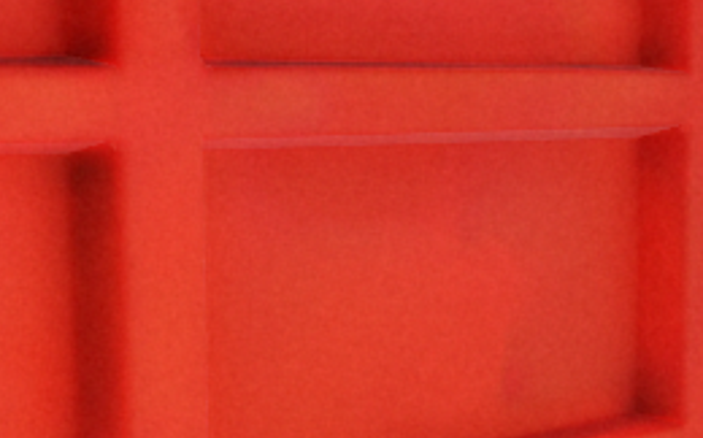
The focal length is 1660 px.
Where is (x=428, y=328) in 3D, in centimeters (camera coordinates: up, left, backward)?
(-2.4, -1.7, -35.9)

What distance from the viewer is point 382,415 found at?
1.149 feet

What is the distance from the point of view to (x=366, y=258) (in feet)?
1.132

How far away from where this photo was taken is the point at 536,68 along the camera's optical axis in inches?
14.23

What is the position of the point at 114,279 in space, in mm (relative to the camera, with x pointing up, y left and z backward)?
(-11, 41, -289)

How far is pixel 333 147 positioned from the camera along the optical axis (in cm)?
33.6

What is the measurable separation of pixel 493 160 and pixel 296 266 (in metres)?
0.061

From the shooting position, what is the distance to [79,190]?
0.293 m

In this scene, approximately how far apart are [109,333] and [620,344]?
0.518ft

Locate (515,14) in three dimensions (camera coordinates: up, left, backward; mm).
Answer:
(46, -37, -373)

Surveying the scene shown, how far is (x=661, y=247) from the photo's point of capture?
1.319 ft

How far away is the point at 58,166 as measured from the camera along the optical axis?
0.293 meters

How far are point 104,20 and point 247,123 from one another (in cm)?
3.3

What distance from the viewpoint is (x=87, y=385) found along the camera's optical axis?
0.966ft

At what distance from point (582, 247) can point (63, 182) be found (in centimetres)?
14.5

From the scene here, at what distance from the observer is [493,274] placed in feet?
1.220
